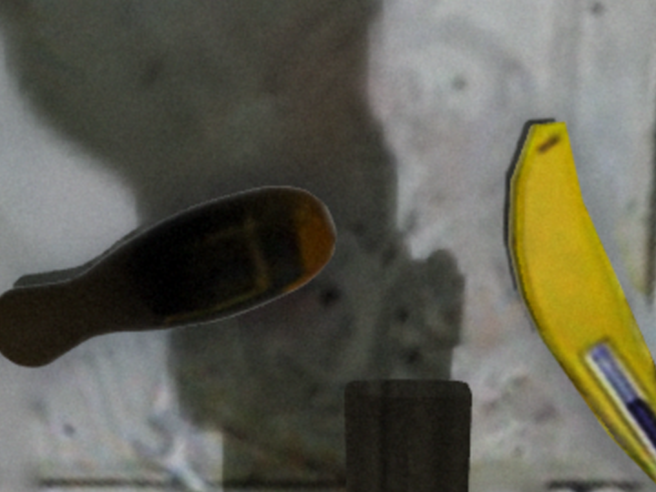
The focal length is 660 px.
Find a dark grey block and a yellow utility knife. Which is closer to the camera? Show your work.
Dark grey block: at (427, 487), depth ≈ 16.0 cm
Yellow utility knife: at (589, 341), depth ≈ 21.3 cm
Comparison: 16.0 < 21.3
Closer to the camera: dark grey block
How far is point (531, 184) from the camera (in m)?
0.204
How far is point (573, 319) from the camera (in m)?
0.212
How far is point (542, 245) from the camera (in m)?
0.207
